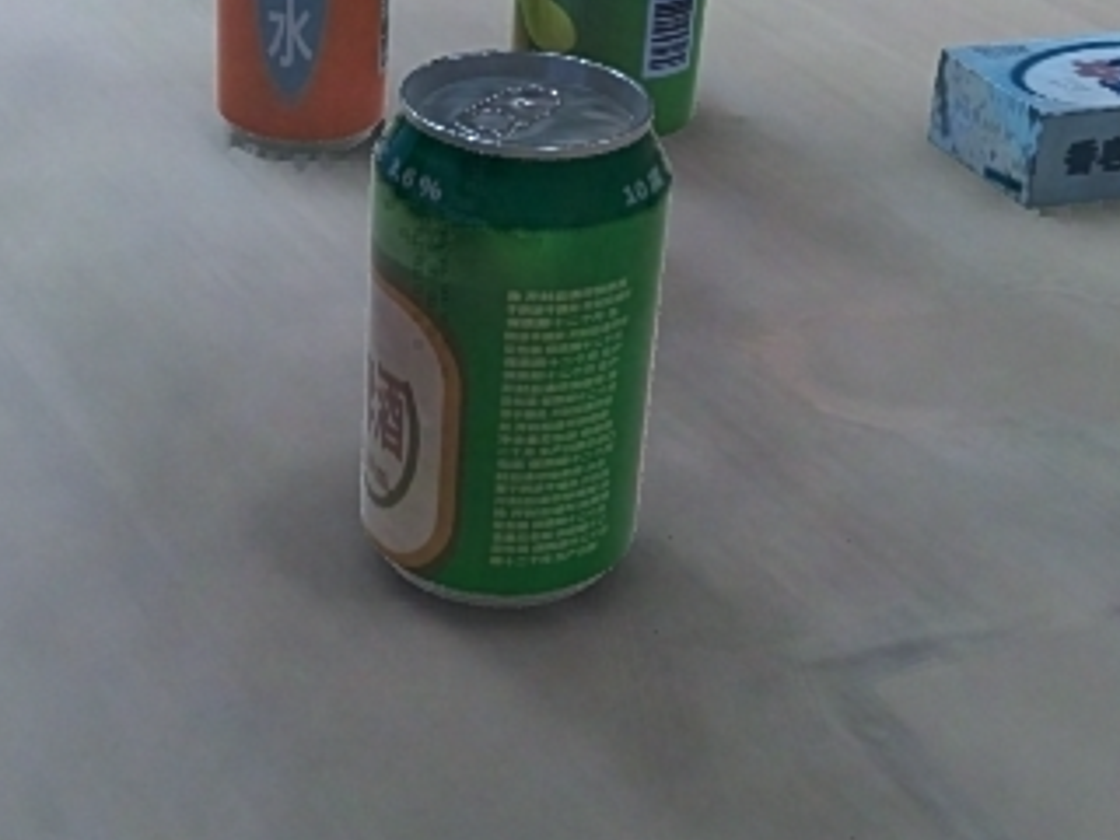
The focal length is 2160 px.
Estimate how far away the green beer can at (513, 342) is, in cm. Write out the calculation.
Physical size ≈ 12.6 cm
Edge pixels: (501, 605), (527, 49)
Size in the image = √((527 - 501)² + (605 - 49)²) = 557 px
Depth = focal length · physical size / size in the image = 2160 · 12.6 / 557 = 48.9 cm
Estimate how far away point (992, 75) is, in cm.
72.2
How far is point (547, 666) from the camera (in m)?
0.479
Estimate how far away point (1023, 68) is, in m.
0.730
